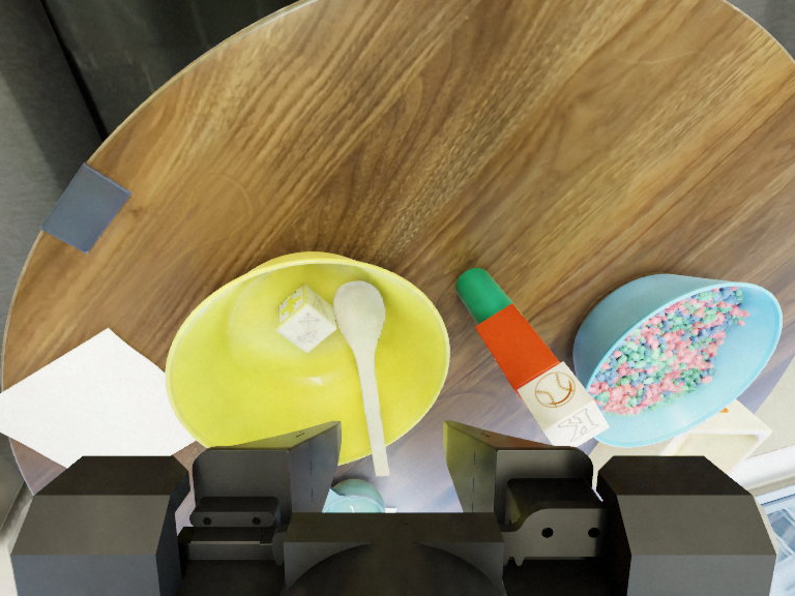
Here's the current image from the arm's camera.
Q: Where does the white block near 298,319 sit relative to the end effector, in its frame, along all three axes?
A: Left 61 mm, up 26 mm and forward 101 mm.
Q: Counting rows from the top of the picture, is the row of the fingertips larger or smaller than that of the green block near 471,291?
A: Larger.
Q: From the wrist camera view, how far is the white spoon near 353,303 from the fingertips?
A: Approximately 142 mm.
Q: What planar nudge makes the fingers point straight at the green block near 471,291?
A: Right 57 mm and up 38 mm.
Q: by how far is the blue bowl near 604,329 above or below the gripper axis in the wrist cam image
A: Up 3 mm.
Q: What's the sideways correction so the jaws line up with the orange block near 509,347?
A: Right 70 mm.
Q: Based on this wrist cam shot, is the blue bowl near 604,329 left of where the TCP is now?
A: No.
